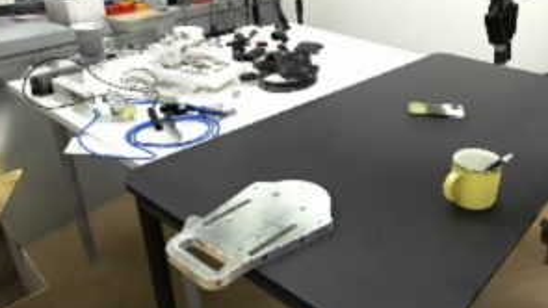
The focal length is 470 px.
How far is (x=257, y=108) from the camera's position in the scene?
134.9 cm

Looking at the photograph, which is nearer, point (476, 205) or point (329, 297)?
point (329, 297)

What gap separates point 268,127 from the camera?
118.4 centimetres

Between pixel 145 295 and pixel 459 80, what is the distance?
1.295 meters

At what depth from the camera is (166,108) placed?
4.306 ft

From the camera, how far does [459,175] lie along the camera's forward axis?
0.786m

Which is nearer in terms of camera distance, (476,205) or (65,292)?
(476,205)

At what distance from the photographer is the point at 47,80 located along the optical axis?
1.464 metres

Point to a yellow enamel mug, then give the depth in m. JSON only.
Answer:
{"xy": [478, 197], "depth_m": 0.793}

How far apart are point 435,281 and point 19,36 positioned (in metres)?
1.734

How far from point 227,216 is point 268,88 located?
2.300 feet

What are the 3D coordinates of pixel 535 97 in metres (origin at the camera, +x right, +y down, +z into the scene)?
(0.798, -0.171, 1.293)

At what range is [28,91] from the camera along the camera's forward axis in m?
1.525

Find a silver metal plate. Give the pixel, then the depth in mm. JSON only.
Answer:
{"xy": [249, 240], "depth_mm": 763}

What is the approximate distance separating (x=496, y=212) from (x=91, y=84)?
1.257 metres

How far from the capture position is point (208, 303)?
5.576 ft

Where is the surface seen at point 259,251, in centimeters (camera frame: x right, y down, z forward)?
(-1.4, 14.6, 73.8)

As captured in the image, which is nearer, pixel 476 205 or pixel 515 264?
pixel 476 205

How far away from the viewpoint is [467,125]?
114.0cm
